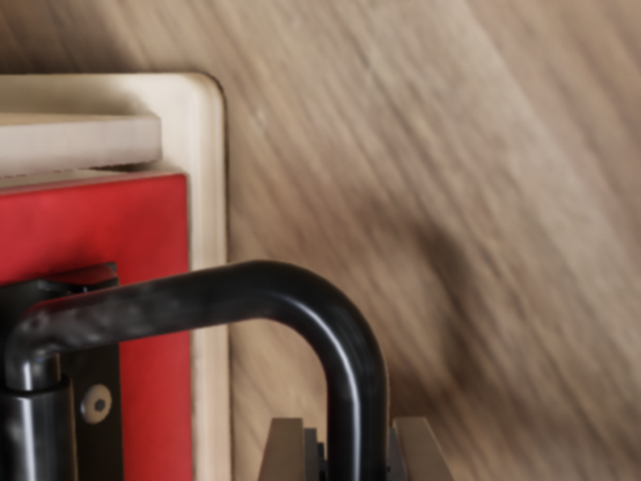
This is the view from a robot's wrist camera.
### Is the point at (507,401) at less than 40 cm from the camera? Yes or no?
yes

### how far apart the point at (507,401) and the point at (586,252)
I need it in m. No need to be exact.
about 0.03 m

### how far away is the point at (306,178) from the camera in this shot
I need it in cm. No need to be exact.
about 17 cm

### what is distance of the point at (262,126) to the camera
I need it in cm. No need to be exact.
about 17 cm

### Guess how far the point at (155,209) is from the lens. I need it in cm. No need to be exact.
about 17 cm

